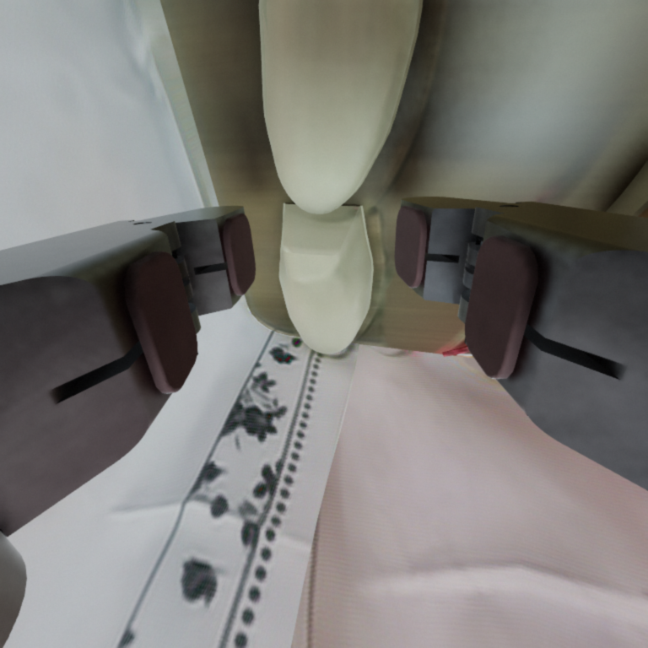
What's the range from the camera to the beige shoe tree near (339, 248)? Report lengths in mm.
194 millimeters
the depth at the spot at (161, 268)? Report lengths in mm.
66 millimeters
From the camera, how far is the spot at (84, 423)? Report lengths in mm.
52 millimeters
